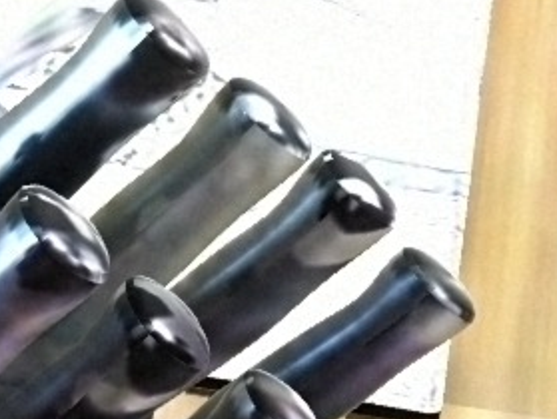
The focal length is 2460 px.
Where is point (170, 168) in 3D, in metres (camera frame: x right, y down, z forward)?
(-0.020, -0.008, 0.458)

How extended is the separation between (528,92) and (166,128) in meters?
0.134

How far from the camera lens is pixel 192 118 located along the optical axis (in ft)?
2.761

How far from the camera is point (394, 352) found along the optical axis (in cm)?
48.5

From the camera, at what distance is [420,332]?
48.1 centimetres

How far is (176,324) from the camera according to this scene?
0.427m

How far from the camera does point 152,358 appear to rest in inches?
16.64

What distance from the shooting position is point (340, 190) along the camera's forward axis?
461 millimetres

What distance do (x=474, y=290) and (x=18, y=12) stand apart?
197 mm

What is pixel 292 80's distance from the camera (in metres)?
0.860

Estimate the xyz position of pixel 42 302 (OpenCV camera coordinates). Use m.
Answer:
(-0.039, 0.015, 0.409)

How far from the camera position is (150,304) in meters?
0.428
